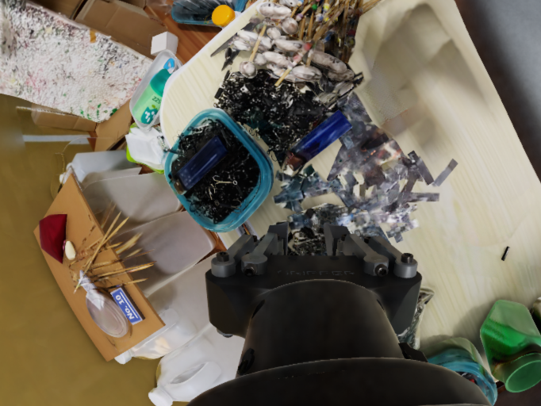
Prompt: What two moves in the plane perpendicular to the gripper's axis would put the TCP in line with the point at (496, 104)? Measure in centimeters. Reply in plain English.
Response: To line the gripper up with the point at (496, 104) in its own frame, it should move 20.7 centimeters to the right and 11.3 centimeters up.

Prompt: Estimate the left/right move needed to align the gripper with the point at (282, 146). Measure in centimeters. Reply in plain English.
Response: The side-to-side move that centers the gripper on the point at (282, 146) is 2.4 centimeters to the left.

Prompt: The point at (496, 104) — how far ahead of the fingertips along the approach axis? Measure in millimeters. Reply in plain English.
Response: The approach-axis offset between the TCP and the point at (496, 104) is 37 millimeters.

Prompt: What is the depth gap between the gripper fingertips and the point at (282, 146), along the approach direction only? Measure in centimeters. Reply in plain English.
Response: To be level with the point at (282, 146), the gripper must still advance 10.5 centimeters.

